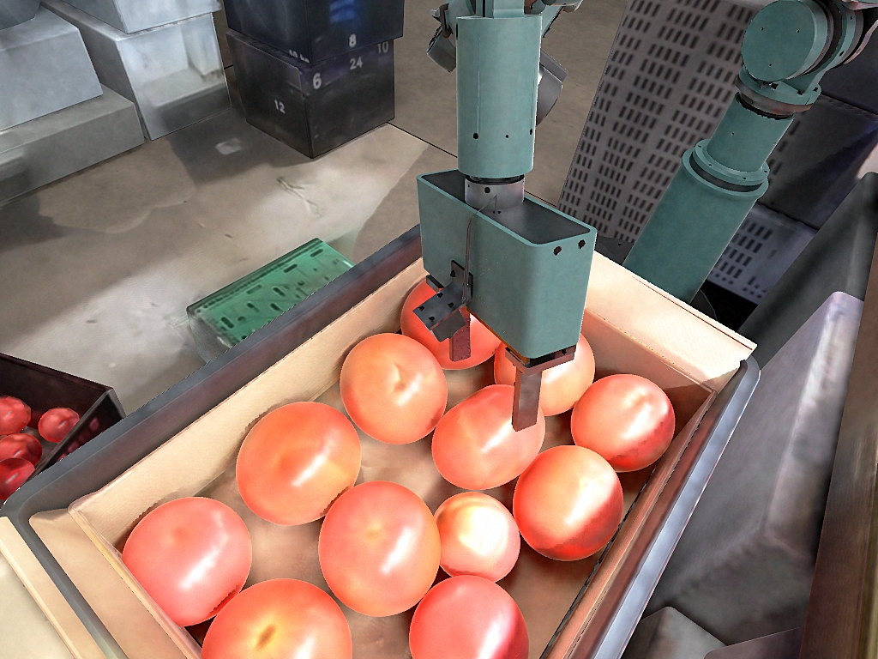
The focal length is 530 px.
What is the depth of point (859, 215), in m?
0.969
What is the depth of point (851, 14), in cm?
76.1
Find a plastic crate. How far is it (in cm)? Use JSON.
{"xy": [109, 448], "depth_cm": 34.4}
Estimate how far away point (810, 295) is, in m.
0.982
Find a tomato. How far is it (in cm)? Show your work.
Location: (612, 417)
Opposite edges: (584, 393), (666, 448)
Apparent span = √((666 − 584)² + (448 − 393)²) = 99 px
Actual span ≈ 8.4 cm
Distance = focal length × actual span / apparent span = 530 × 8.4 / 99 = 45.0 cm
